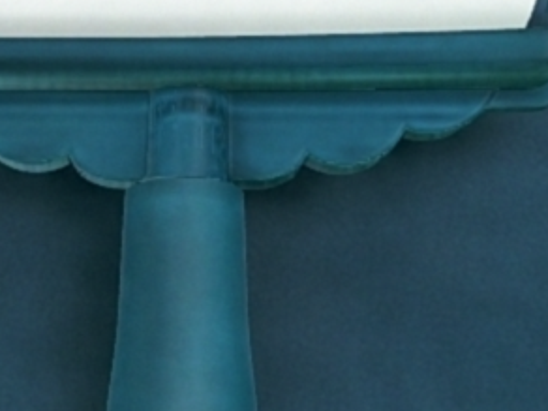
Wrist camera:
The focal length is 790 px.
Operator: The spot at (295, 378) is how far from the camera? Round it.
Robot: Looks like 20 centimetres.
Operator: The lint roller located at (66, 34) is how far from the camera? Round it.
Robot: Looks like 18 centimetres.
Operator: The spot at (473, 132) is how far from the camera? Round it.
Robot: Looks like 22 centimetres.
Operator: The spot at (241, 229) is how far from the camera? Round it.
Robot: Looks like 17 centimetres.
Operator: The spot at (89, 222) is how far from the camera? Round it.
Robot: Looks like 20 centimetres.
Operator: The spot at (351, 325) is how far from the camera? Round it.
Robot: Looks like 21 centimetres.
